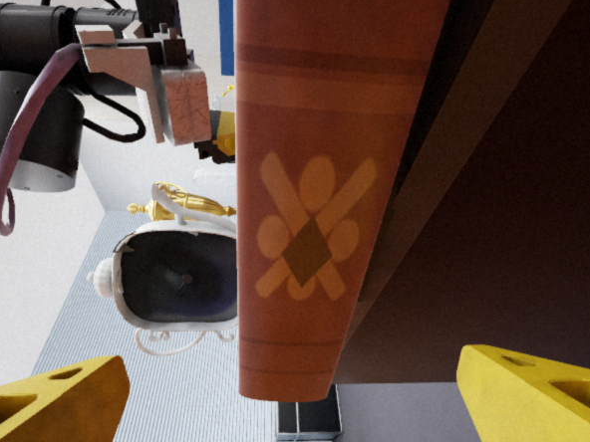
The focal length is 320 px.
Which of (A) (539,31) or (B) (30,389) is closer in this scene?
(B) (30,389)

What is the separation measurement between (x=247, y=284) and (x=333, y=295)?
0.030 meters

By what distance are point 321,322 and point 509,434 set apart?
0.063 metres

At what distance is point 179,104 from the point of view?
0.173 metres

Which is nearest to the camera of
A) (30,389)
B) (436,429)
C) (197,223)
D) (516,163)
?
(30,389)

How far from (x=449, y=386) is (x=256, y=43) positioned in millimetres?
1355

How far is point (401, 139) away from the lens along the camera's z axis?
0.081 meters

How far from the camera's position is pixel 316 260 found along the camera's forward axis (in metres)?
0.102

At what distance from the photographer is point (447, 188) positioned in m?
0.163

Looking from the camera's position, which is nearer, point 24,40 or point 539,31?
point 539,31

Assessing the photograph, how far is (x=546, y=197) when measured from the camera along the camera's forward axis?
174 mm

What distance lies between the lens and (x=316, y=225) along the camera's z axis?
0.093m

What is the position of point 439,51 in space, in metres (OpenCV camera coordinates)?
(0.055, -0.065, 0.126)

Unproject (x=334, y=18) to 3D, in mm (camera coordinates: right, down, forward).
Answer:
(8, -39, 63)

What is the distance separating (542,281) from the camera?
0.817 ft

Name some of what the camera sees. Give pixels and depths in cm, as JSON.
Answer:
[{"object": "white teapot ornament", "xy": [179, 272], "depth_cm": 43.9}, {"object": "book", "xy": [307, 114], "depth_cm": 7.4}]

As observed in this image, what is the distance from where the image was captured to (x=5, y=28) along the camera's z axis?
0.201 metres

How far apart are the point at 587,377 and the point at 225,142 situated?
25.1 cm
